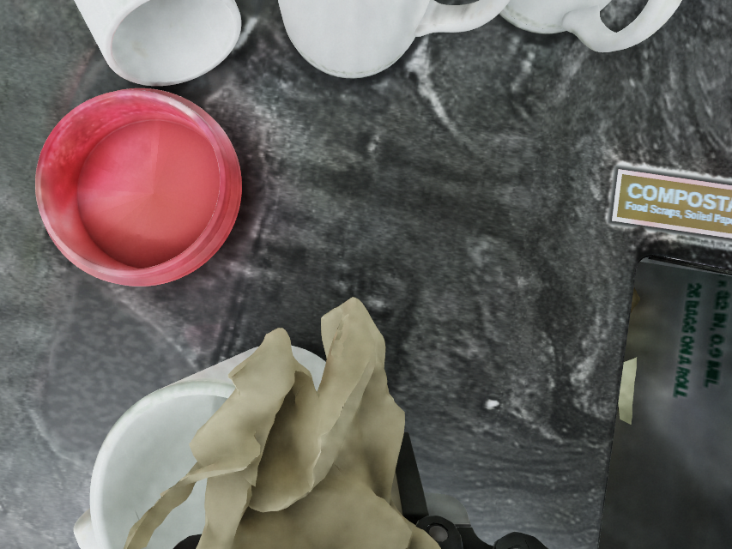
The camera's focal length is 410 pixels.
Measure how far the point at x=557, y=285 and the crumpled brown paper at x=314, y=467 are from each other.
a. 7.7 in
b. 10.8 in
c. 15.2 in
a
What's the depth of the crumpled brown paper at x=314, y=467 in this frame?
a. 6.4 in
b. 13.3 in
c. 3.1 in
d. 27.7 in
c
How much greater is the camera distance to the point at x=664, y=447 than to the point at x=557, y=285?
a. 10.3 in
b. 7.3 in
c. 14.5 in
b
does the red lid at x=158, y=209 sit further than 5 in away from the lens
a. Yes
b. No
a
What distance is the point at x=391, y=105 from the camera at?
a. 9.1 in
b. 5.1 in
a
